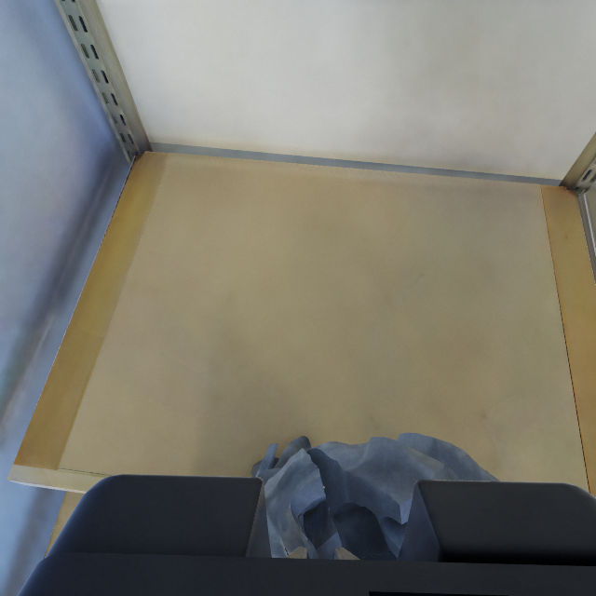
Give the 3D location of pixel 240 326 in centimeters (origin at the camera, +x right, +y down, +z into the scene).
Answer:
(-6.5, 3.2, 53.5)

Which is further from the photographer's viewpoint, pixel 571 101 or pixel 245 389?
pixel 571 101

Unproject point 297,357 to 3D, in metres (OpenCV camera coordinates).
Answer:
(-0.001, 0.064, 0.516)

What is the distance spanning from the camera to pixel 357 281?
1.845ft

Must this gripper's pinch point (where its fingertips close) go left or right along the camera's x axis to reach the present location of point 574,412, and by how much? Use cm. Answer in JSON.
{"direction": "right", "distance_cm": 27.4}

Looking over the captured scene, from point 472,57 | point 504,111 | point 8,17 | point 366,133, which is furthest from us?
point 366,133

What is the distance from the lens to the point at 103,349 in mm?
524

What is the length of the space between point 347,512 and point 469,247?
0.440 metres

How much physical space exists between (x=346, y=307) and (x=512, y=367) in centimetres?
18.8

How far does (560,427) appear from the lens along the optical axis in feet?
1.560

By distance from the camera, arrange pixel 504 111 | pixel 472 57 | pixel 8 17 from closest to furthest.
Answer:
pixel 8 17 < pixel 472 57 < pixel 504 111

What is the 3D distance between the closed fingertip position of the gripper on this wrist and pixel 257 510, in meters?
0.118

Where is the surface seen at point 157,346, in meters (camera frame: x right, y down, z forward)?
(-0.155, 0.054, 0.524)

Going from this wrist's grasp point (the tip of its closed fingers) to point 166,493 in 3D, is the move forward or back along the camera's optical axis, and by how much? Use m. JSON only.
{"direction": "back", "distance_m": 0.100}

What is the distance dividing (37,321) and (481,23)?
58.8cm

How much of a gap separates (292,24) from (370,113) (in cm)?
14.5

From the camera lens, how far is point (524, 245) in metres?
0.585

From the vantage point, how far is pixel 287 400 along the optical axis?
493 millimetres

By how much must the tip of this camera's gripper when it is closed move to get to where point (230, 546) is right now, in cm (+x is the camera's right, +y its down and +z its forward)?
(-1.3, -5.9, -10.6)

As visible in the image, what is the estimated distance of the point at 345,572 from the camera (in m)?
0.041

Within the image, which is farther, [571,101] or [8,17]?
[571,101]

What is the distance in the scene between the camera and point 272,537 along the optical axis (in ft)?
0.605

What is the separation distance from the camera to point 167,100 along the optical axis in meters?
0.629

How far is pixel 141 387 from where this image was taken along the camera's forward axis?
50.2 cm

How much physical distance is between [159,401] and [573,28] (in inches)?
22.35

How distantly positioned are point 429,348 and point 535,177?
1.055ft

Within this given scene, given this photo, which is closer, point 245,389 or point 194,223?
point 245,389
